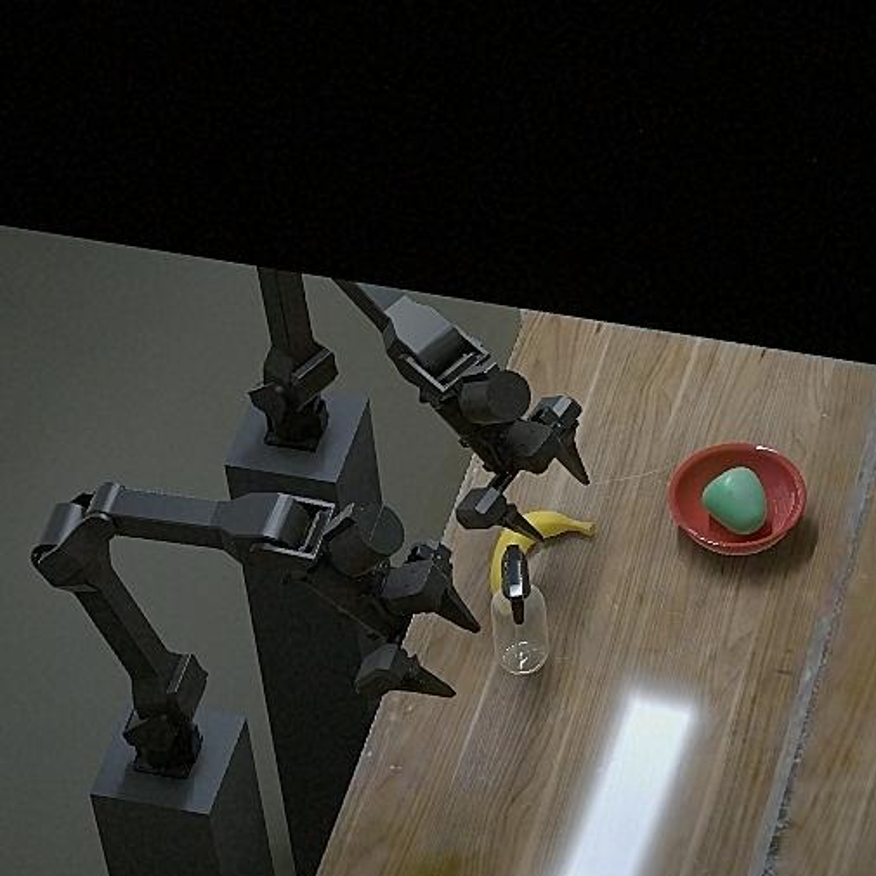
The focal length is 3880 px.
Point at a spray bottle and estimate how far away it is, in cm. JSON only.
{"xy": [517, 640], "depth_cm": 437.0}
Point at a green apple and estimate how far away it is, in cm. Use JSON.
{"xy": [739, 509], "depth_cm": 450.7}
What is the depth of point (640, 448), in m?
4.650
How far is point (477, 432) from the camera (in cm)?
434.6
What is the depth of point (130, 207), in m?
2.700
